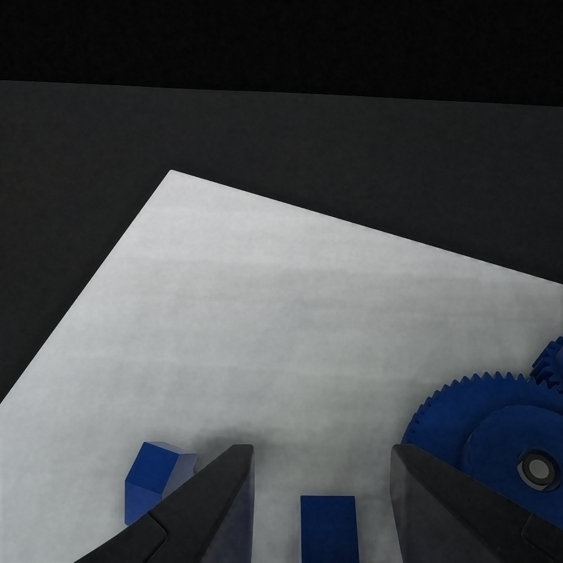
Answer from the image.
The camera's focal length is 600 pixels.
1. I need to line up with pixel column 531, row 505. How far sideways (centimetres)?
right by 5.0 cm
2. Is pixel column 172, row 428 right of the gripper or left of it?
left
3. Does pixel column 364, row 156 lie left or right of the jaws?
right
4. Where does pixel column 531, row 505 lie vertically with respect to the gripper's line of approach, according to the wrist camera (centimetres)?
down by 1.9 cm
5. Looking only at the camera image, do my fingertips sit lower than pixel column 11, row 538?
no
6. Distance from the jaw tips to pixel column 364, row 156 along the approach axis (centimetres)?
approx. 14.6 cm
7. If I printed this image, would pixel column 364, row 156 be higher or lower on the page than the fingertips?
higher
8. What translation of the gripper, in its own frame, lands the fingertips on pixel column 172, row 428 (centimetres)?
left by 3.9 cm; down by 1.5 cm; forward by 5.2 cm
